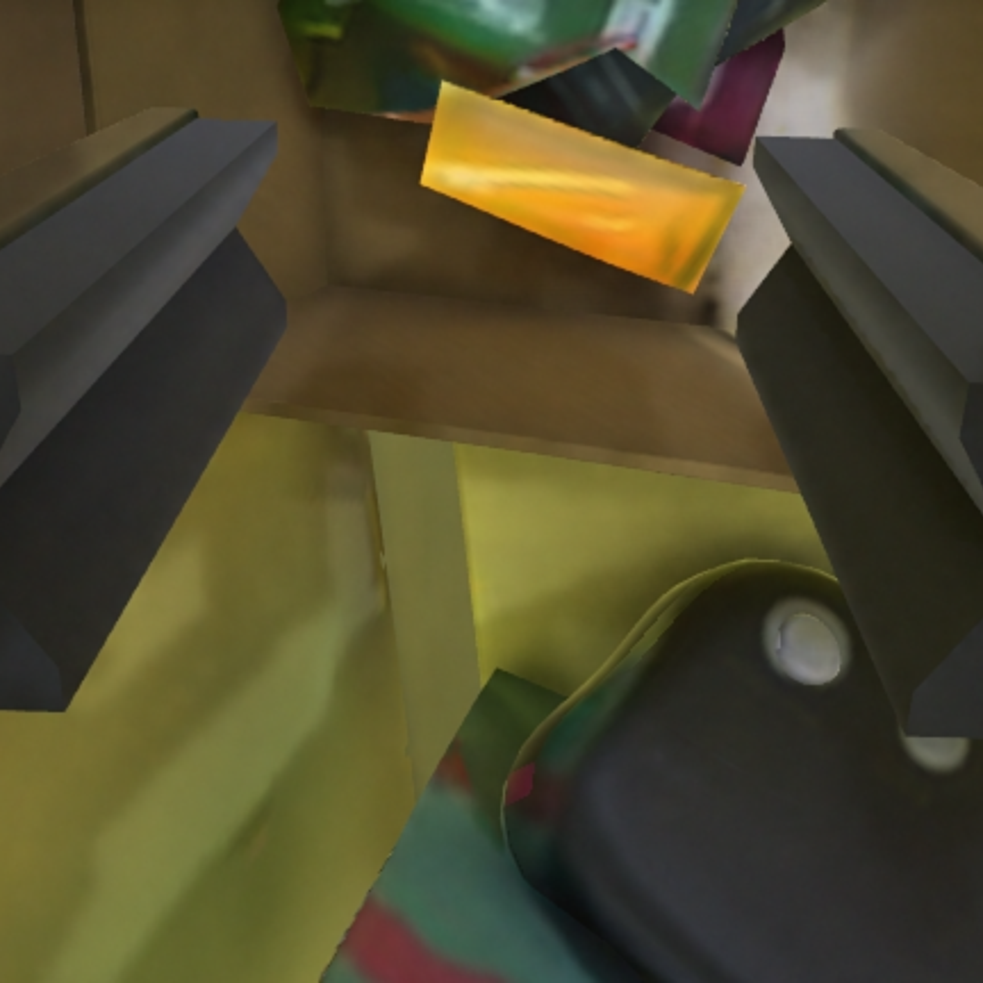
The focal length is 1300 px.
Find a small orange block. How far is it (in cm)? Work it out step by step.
Position in the image: (474, 144)
Edges: (430, 139), (718, 239)
Size in pixels = √((718 − 430)² + (239 − 139)²) = 305 px
True size ≈ 3.8 cm
Distance from the camera = focal length × true size ÷ size in pixels = 1300 × 3.8 ÷ 305 = 16.2 cm
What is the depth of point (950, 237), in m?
0.087
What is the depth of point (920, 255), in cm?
8.2
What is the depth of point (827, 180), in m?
0.103
